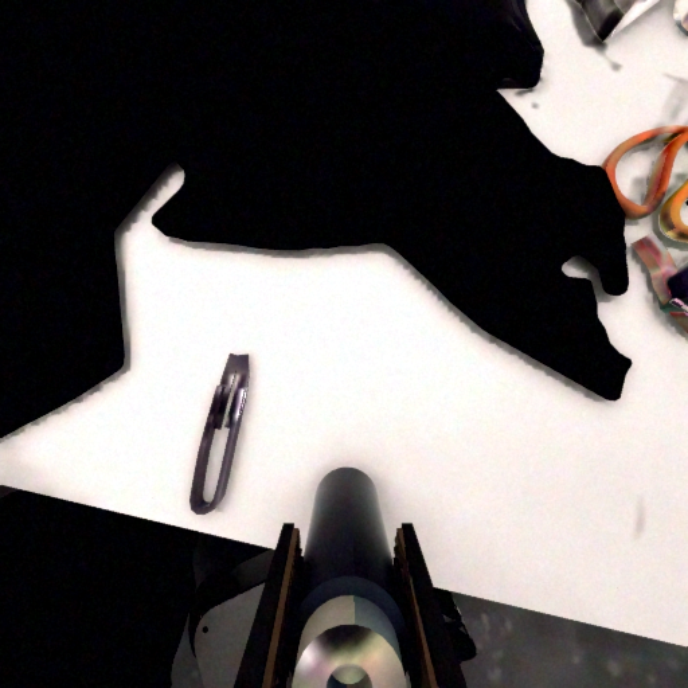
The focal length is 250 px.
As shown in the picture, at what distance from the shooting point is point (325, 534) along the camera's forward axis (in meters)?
0.094

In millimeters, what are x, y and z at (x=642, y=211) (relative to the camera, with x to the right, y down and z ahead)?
(240, -106, 196)

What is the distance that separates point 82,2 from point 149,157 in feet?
0.548

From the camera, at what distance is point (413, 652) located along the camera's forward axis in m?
0.071

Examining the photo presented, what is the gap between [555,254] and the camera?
0.620 ft

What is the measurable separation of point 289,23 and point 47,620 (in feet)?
2.818

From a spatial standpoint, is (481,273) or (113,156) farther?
(113,156)

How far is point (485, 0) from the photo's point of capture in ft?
0.712

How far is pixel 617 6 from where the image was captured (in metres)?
0.224

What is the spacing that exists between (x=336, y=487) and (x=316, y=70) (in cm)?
32.0

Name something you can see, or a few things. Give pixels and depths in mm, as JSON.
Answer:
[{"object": "dark metallic clipper", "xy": [235, 409], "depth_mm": 176}, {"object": "orange handled scissors", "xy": [671, 135], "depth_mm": 212}, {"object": "pinkish curved strip", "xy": [661, 261], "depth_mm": 190}]

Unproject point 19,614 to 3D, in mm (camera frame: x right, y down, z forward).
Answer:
(-528, 441, 399)

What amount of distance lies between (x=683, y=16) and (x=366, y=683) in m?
0.551

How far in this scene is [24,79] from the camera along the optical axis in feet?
0.699

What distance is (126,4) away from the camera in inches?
8.52

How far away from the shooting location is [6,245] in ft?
0.615

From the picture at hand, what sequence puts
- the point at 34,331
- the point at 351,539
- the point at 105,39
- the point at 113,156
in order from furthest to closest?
the point at 105,39
the point at 113,156
the point at 34,331
the point at 351,539

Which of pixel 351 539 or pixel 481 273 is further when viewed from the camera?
pixel 481 273
